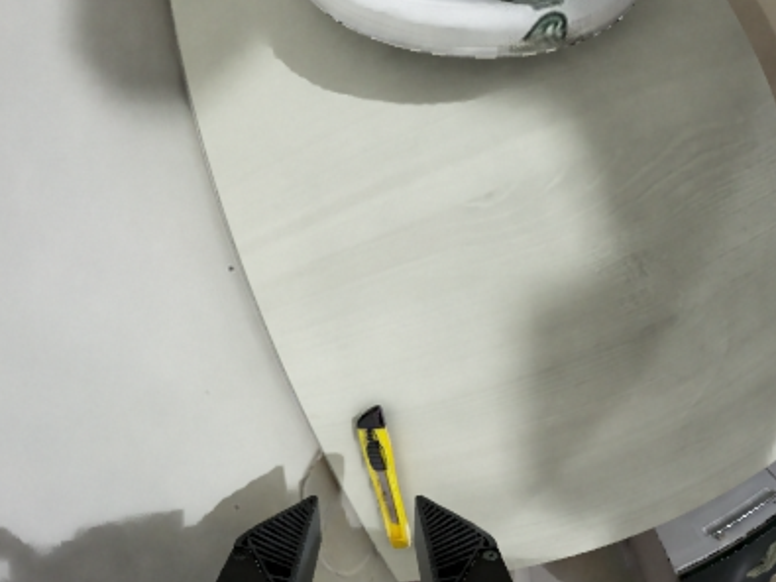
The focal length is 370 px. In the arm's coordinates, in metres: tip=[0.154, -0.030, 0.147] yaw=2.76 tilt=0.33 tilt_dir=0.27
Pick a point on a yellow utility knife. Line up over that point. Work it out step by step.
Yellow utility knife: pixel (399, 529)
Where the gripper would land: (400, 433)
Offset right in the picture ≈ 0.004 m
Offset up in the picture ≈ -0.085 m
Picture right, in the arm's axes = (cos(yaw), sin(yaw)) = (cos(2.76), sin(2.76)) = (-0.928, 0.372)
Picture up, in the arm's axes = (-sin(yaw), cos(yaw)) = (-0.372, -0.928)
Move = offset right × picture right + offset up × picture up = 0.004 × (-0.928, 0.372) + (-0.085) × (-0.372, -0.928) = (0.028, 0.080) m
Goal = tip + move = (0.154, -0.030) + (0.028, 0.080) = (0.182, 0.050) m
Length of the move = √(0.028² + 0.080²) = 0.085 m
Lined up before moving (within 0.02 m)? 0.085 ≥ 0.02, so no
